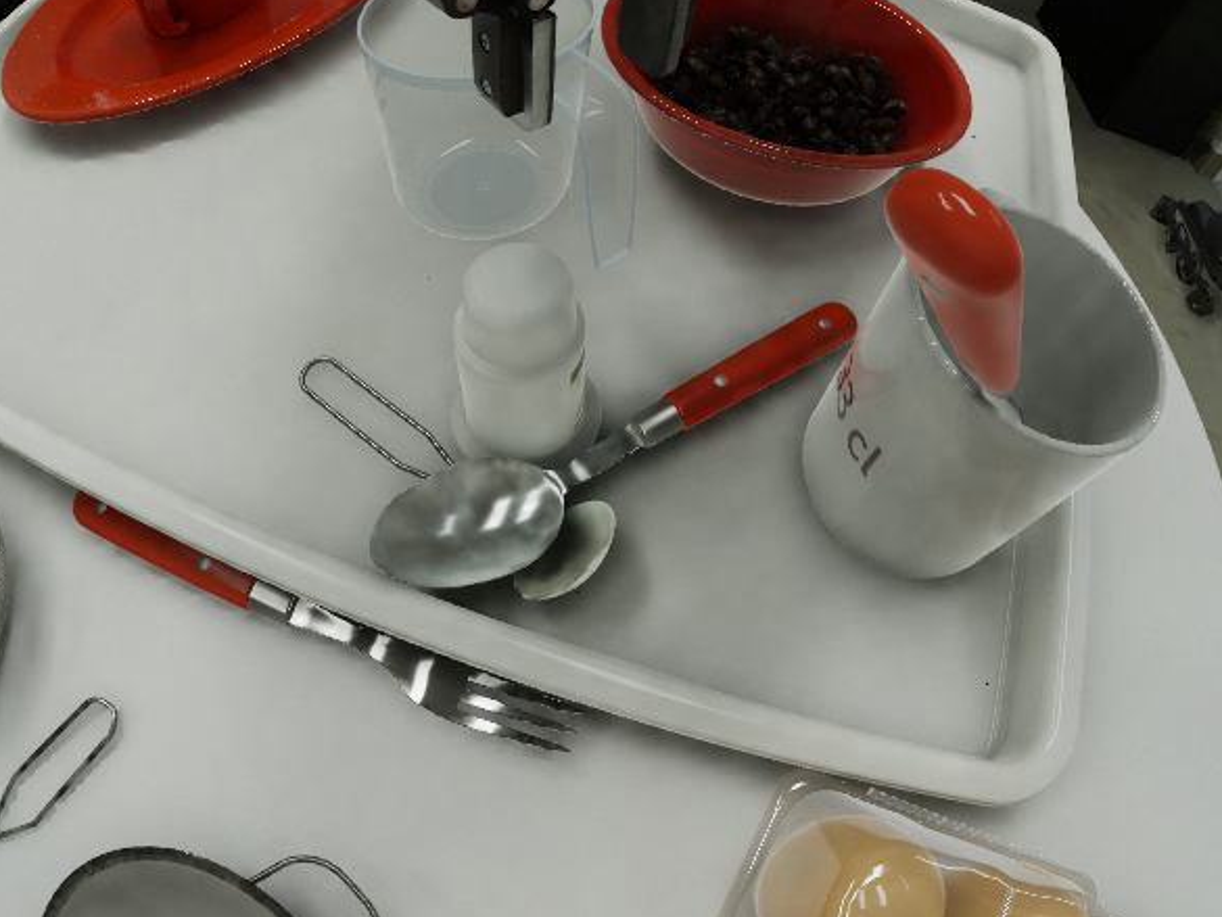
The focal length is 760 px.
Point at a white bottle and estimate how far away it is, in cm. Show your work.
Location: (535, 377)
Opposite edges: (455, 352), (584, 358)
Span in the image = √((584 - 455)² + (358 - 352)²) = 129 px
Real span ≈ 3.6 cm
Depth = focal length × real span / span in the image = 760 × 3.6 / 129 = 21.2 cm
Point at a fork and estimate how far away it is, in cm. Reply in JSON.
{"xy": [427, 679], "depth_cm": 20.6}
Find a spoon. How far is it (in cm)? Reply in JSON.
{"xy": [483, 514], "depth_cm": 22.4}
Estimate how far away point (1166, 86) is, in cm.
156.2
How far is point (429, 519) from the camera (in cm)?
21.2
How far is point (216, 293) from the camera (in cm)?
24.3
